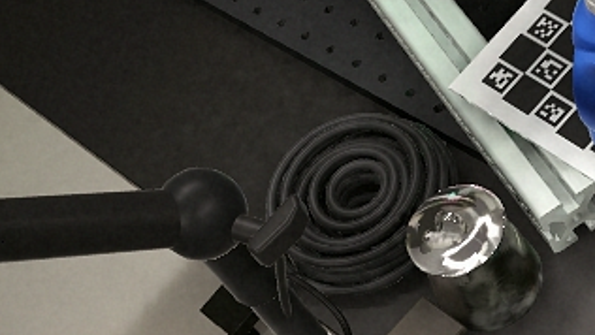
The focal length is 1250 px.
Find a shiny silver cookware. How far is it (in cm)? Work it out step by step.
Pixel: (441, 245)
Opposite edges: (406, 231), (504, 231)
Span in pixels = 504 - 406 = 98 px
Real span ≈ 5.5 cm
Distance from the camera = focal length × real span / span in pixels = 1250 × 5.5 / 98 = 70.2 cm
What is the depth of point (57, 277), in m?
1.879
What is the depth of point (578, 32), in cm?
59.5
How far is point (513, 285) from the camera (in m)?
0.685
